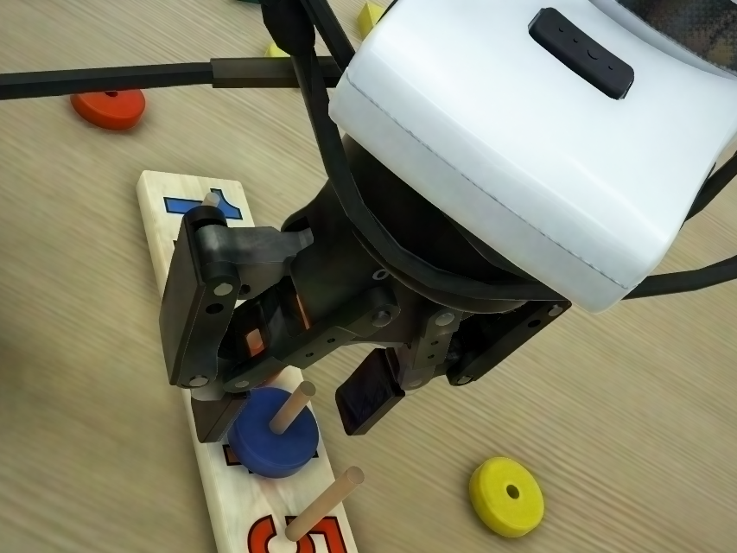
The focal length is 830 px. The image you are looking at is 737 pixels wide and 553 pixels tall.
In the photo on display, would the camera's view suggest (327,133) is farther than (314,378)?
No

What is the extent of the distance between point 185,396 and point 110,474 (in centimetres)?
4.6

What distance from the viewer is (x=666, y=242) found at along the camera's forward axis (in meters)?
0.139

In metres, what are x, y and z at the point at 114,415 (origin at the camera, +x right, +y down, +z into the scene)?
(-0.101, 0.055, 0.330)

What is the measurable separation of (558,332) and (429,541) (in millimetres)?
188

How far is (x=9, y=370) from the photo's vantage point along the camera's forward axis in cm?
32.1

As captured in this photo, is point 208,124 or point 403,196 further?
point 208,124

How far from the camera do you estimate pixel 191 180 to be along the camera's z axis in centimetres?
41.6

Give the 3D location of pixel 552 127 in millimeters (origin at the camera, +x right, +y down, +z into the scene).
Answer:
(31, -25, 139)

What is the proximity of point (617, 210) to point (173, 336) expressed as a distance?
15.3cm

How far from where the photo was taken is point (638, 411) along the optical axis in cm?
49.8

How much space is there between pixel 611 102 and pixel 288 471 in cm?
22.3

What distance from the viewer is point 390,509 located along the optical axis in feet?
1.201

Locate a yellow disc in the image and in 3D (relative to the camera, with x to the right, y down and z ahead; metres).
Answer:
[500,491], at (0.062, 0.101, 0.389)

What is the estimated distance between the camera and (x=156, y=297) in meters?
0.376

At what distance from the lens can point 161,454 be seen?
32.9cm

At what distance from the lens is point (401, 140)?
141mm

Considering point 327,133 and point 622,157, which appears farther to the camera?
point 327,133
